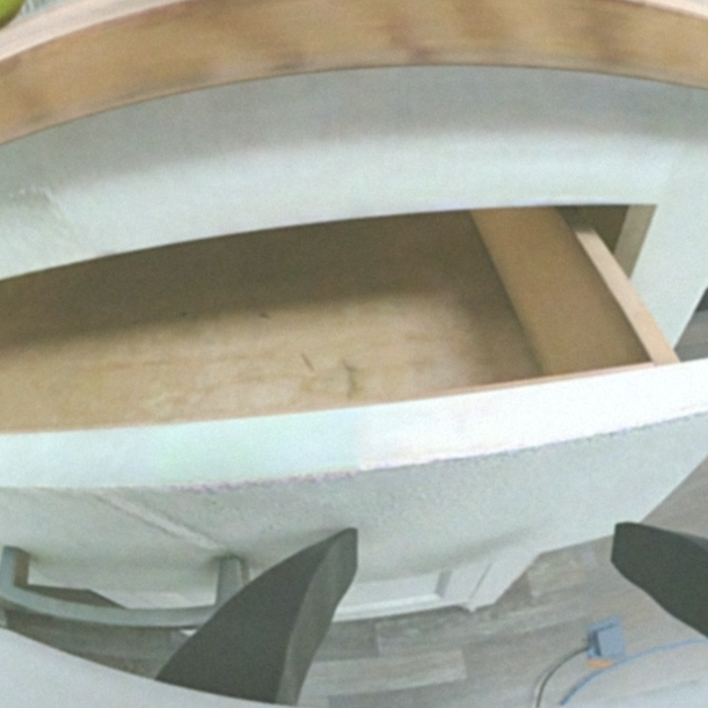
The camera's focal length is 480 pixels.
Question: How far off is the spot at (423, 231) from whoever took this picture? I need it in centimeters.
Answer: 35.4

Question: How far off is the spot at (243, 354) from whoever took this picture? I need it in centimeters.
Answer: 28.6

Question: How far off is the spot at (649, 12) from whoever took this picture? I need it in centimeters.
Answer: 9.1

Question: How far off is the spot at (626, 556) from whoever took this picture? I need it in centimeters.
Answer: 13.3

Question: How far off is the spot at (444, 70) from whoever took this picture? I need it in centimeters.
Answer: 12.9

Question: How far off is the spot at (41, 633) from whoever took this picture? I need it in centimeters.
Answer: 78.3

